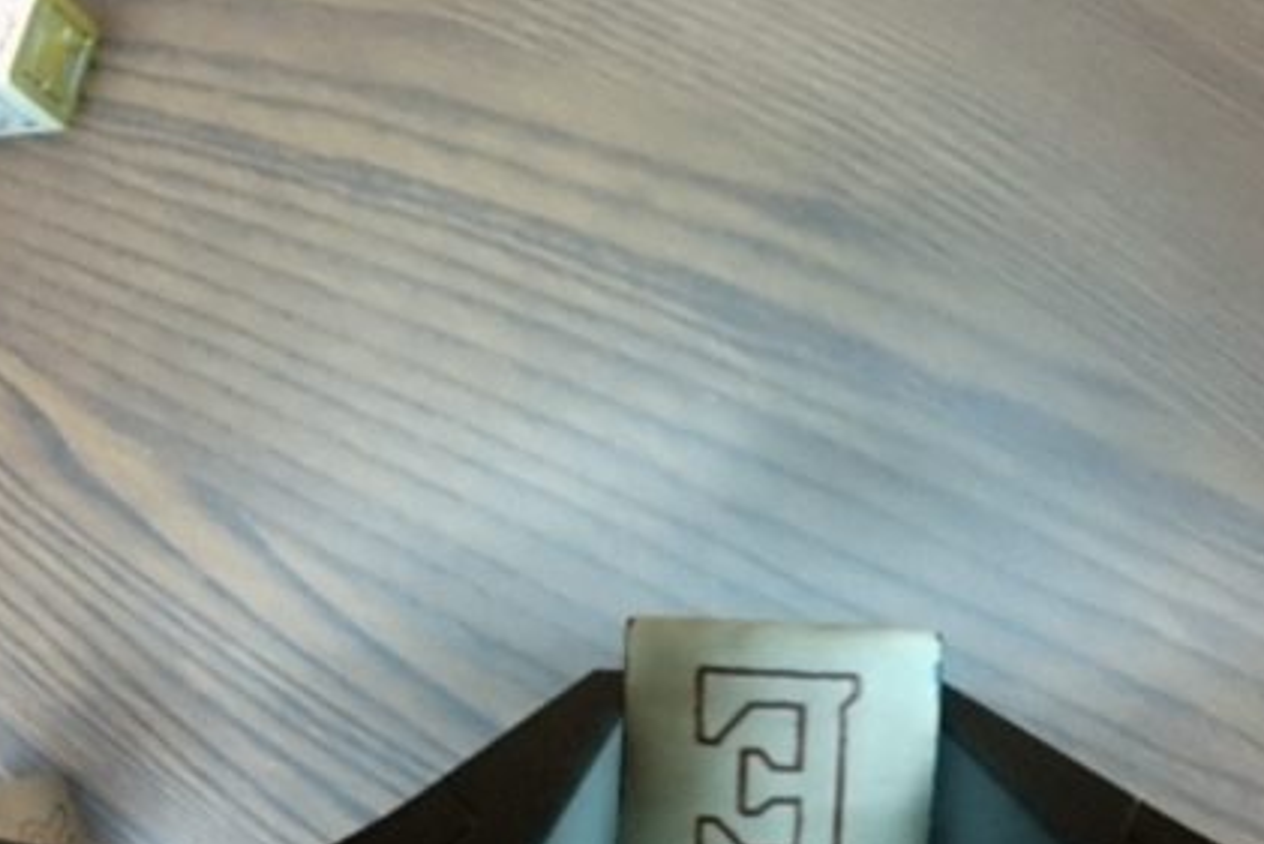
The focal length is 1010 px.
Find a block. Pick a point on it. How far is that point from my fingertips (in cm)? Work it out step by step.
Where the fingertips would meet: pixel (749, 721), depth ≈ 11.0 cm
Block: pixel (836, 809), depth ≈ 9.2 cm
Forward = object depth − fingertip depth = 9.2 − 11.0 = -1.8 cm
Right of the fingertips ≈ 0.7 cm
Down from the fingertips ≈ 0.6 cm
Distance = √(forward² + right² + down²) = √((-1.8)² + 0.7² + 0.6²) = 2.0 cm
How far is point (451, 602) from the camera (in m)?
0.198
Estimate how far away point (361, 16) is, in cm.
20.4
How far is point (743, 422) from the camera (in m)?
0.200
